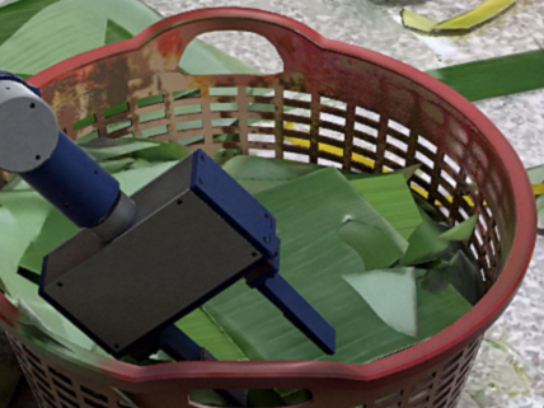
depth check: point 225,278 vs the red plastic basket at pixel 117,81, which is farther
The red plastic basket at pixel 117,81
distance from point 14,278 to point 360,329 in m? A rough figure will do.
Roughly 0.3 m
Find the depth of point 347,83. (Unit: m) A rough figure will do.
Roughly 2.2 m
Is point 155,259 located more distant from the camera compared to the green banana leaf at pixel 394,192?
No
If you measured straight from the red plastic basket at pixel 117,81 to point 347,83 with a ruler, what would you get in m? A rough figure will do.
Roughly 0.2 m
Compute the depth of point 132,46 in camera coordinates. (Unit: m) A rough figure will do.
Roughly 2.1 m
